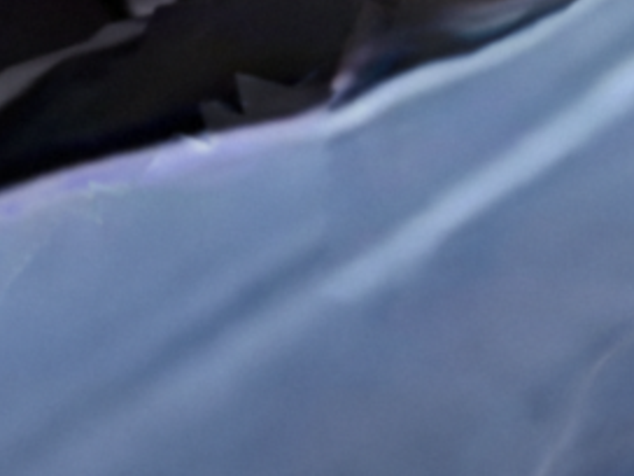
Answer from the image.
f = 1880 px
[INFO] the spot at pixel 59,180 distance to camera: 24.5 cm
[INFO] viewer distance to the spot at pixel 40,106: 24.8 cm
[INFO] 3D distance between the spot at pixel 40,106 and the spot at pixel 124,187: 1.6 cm
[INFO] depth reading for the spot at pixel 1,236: 24.3 cm
